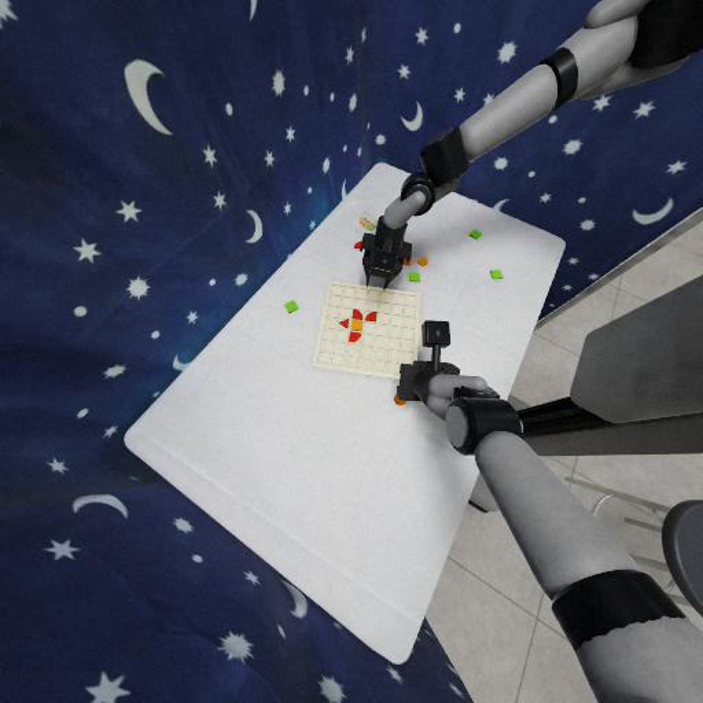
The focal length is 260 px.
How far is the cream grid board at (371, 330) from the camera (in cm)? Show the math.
Actual size ≈ 22.0 cm
Endpoints: (321, 323), (418, 337)
Apparent size = √((418 − 321)² + (337 − 323)²) = 98 px
Distance = focal length × actual size / apparent size = 260 × 22.0 / 98 = 58.4 cm
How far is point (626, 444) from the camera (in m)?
0.53
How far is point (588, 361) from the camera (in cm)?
46.8
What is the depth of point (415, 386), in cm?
44.0
